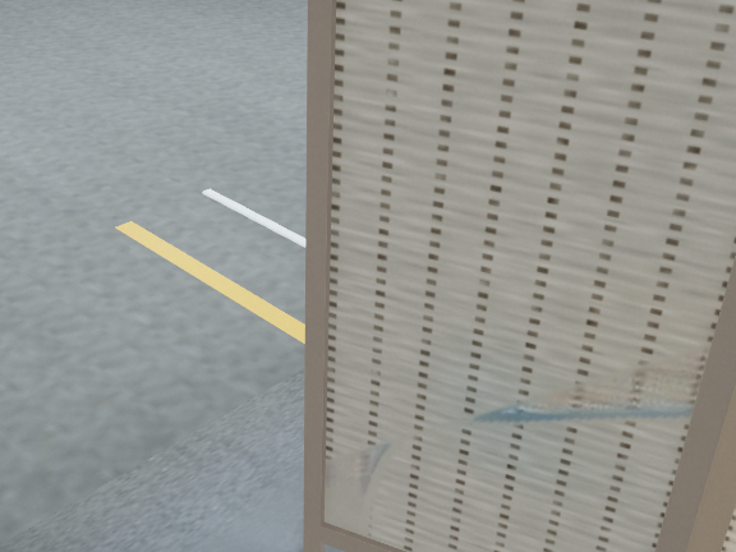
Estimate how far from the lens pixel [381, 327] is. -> 1181 mm
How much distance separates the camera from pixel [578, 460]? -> 1150 mm
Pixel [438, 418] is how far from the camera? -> 1211 mm
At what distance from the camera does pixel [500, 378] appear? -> 1142 mm
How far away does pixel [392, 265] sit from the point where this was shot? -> 1130 mm
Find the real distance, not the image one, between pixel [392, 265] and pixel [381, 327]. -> 91 mm
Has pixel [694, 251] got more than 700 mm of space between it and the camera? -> yep
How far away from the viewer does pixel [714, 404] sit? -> 1025 mm
